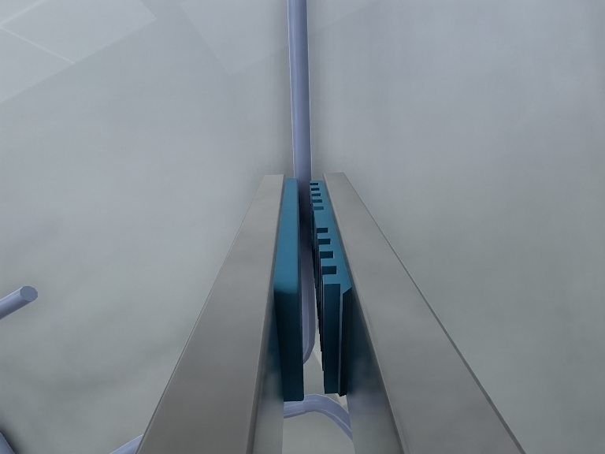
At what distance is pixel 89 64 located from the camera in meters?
0.097

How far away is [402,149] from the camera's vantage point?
103 millimetres

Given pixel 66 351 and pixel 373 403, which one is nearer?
pixel 373 403

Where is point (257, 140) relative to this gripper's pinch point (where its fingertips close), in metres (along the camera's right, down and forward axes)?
(-0.016, -0.026, 0.019)

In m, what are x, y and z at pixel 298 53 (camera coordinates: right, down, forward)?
(-0.001, -0.043, 0.074)

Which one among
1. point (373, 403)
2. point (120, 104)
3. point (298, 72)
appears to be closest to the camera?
point (373, 403)

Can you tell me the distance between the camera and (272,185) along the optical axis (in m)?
0.069

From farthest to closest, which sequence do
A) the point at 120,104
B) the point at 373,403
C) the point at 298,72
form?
the point at 120,104
the point at 298,72
the point at 373,403

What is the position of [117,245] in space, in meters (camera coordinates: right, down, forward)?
(-0.066, 0.007, 0.107)

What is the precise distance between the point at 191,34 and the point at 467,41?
88 millimetres

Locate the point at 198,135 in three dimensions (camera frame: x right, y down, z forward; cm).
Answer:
(-3.5, -3.1, 10.1)

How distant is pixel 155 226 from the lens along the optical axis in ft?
0.349

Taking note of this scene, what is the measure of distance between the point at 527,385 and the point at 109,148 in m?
0.179

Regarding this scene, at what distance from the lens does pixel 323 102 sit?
0.327ft

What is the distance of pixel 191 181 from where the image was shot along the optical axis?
4.08 inches

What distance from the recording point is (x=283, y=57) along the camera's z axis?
0.319 feet

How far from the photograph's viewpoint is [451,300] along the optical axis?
113 mm

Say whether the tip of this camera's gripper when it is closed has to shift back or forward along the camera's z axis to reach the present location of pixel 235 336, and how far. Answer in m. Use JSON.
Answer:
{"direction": "back", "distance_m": 0.055}

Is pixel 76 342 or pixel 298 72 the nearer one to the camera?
pixel 298 72

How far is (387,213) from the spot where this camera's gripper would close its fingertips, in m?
0.038

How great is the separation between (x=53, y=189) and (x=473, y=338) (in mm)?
162

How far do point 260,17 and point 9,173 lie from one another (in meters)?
0.099

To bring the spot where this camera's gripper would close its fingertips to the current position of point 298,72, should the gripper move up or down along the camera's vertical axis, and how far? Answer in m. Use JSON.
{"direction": "up", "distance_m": 0.035}

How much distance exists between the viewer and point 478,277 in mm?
111

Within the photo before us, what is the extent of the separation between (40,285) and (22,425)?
0.198ft

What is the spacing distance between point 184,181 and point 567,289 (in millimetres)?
145
